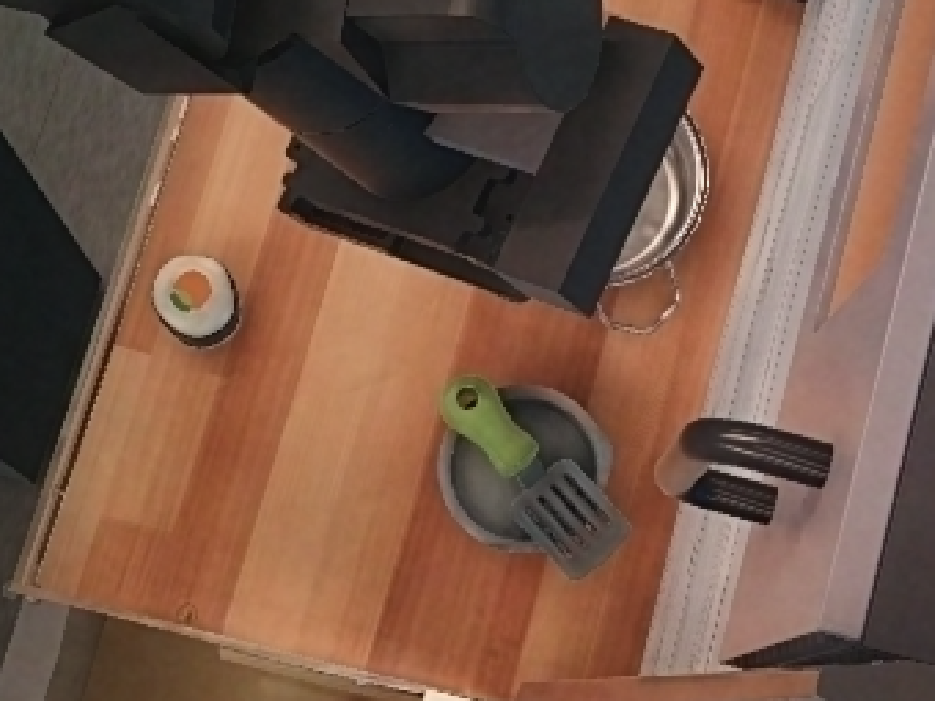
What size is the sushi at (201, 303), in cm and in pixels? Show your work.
True size ≈ 4.0 cm
Opposite edges: (165, 266), (233, 335)
Size in the image = sqrt((233 - 165)^2 + (335 - 266)^2) = 97 px
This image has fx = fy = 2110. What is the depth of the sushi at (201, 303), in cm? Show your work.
Depth = focal length * true size / size in the image = 2110 * 4.0 / 97 = 87.0 cm
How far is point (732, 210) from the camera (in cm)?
91.7
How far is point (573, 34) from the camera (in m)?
0.624
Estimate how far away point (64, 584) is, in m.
0.843
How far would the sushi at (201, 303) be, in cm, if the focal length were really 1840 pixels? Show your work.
Depth = focal length * true size / size in the image = 1840 * 4.0 / 97 = 75.9 cm
